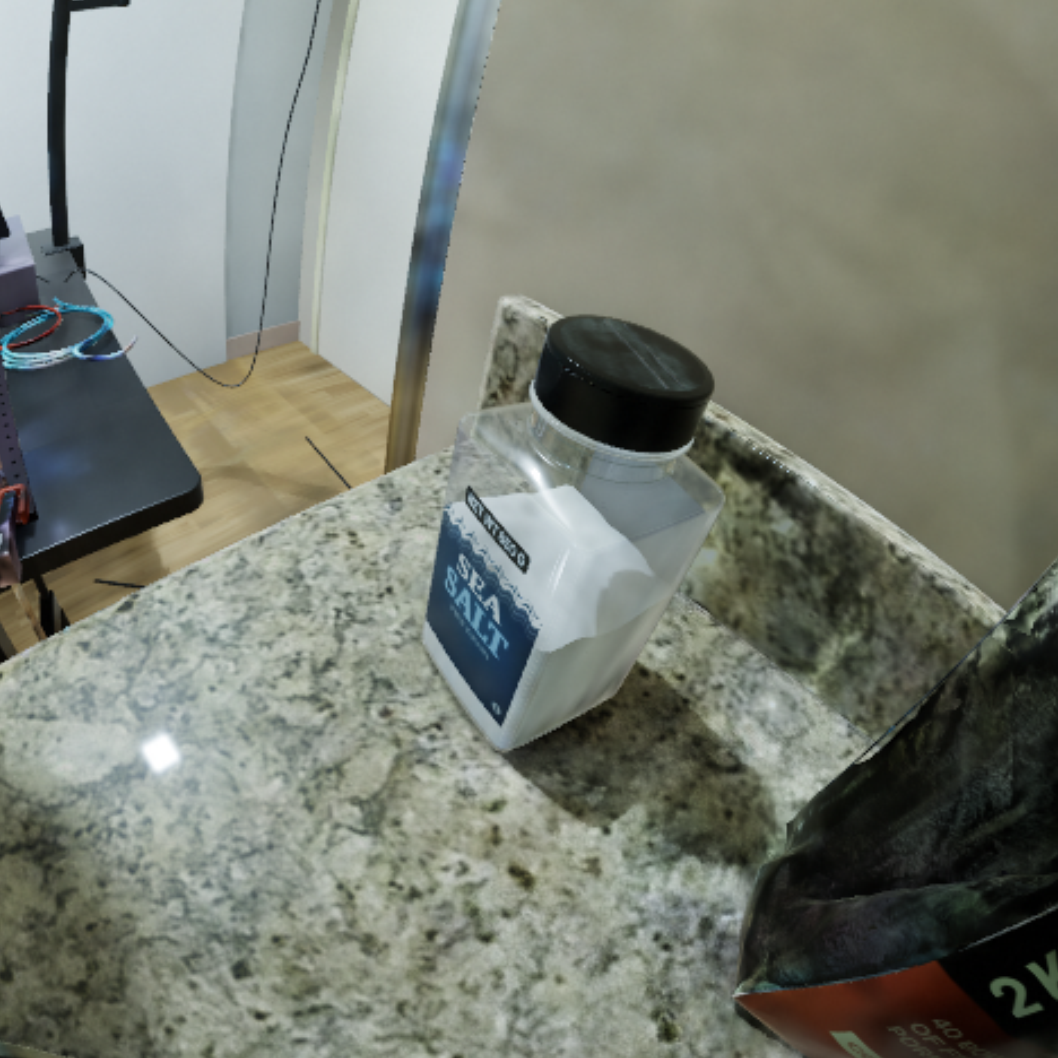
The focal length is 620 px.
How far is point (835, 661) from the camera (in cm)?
30.0
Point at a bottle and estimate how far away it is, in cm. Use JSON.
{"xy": [552, 498], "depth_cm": 18.0}
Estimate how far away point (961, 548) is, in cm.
24.7
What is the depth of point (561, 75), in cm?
27.8
